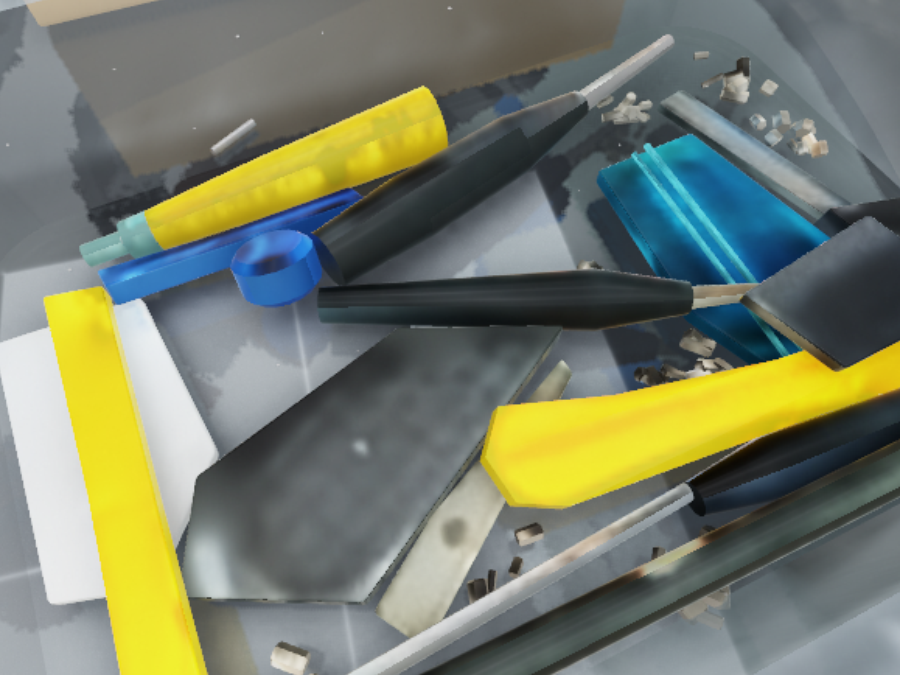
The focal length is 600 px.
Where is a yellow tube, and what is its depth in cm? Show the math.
Location: (289, 181)
Opposite edges: (155, 239), (441, 115)
Span in pixels = sqrt((441 - 155)**2 + (239 - 115)**2) = 312 px
Real span ~ 5.3 cm
Distance from the camera = focal length * real span / span in pixels = 600 * 5.3 / 312 = 10.2 cm
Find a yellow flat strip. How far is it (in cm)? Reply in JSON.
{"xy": [112, 454], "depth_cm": 8.3}
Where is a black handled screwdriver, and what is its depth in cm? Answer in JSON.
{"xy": [495, 300], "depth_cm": 9.3}
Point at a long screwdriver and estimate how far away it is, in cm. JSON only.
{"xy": [773, 470], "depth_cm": 8.0}
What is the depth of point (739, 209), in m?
0.11
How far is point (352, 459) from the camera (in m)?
0.09
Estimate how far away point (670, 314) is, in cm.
9.4
